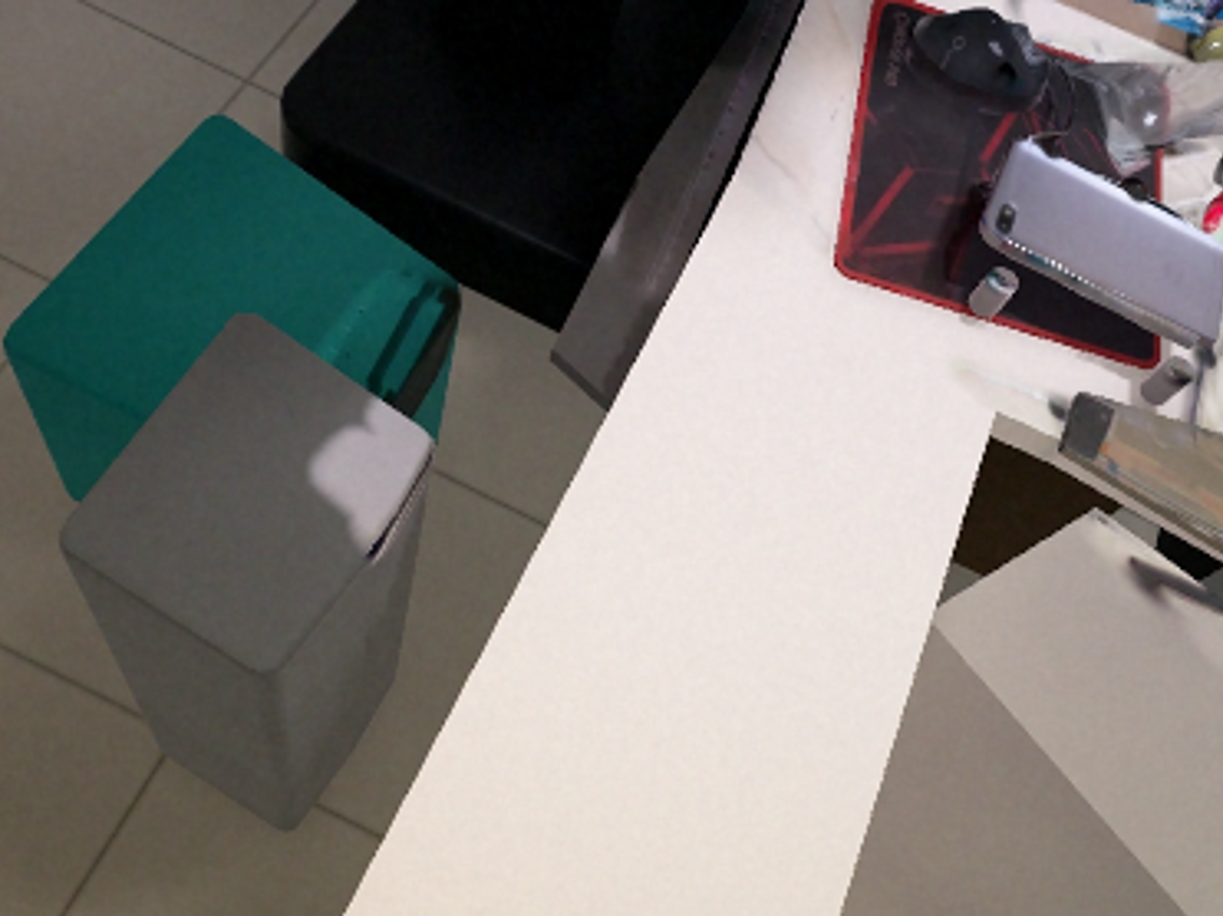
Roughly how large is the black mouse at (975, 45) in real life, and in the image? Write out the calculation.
Real span: about 9.3 cm
Endpoints: (920, 20), (1047, 78)
Apparent span = sqrt((1047 - 920)^2 + (78 - 20)^2) = 140 px
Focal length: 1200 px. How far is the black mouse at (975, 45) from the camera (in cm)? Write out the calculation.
Distance = focal length * real span / apparent span = 1200 * 9.3 / 140 = 79.7 cm
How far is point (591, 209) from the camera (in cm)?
136.5
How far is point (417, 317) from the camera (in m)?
1.148
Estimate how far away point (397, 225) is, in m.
1.398
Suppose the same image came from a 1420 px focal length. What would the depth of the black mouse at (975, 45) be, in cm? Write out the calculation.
Distance = focal length * real span / apparent span = 1420 * 9.3 / 140 = 94.3 cm
